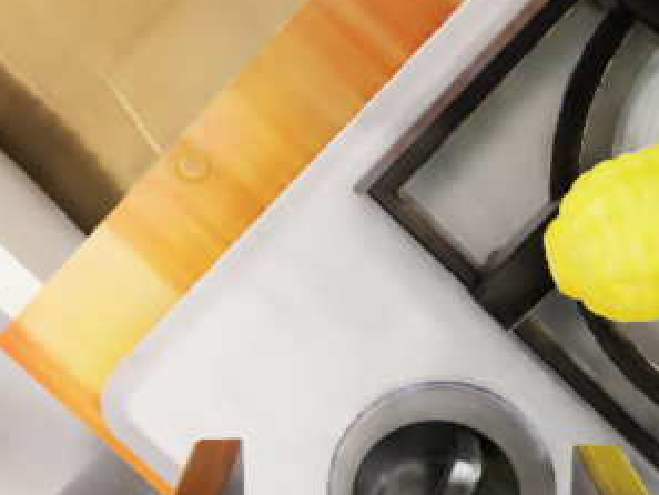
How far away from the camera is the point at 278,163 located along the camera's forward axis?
298 mm

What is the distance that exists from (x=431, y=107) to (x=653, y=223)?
0.206 ft

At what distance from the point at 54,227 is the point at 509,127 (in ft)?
0.463

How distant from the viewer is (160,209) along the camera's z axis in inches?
11.83

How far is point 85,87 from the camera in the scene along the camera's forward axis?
0.384 m

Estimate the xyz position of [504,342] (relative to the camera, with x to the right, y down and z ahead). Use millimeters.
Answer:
(38, 21, 287)

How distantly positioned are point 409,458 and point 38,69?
0.174 m

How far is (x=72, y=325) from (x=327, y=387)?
0.061 metres

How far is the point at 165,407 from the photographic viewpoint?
29.3 centimetres

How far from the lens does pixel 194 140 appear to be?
0.298 metres

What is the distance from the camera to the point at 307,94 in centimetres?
29.6

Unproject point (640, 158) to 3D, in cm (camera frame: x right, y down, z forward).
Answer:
(5.7, -1.6, 24.2)

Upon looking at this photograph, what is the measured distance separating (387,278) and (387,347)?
0.015 m

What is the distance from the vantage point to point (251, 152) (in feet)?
0.977

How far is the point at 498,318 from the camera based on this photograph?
0.267 meters

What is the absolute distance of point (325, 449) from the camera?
11.50 inches

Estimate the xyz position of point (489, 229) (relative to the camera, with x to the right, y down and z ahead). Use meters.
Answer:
(0.034, -0.004, 0.284)
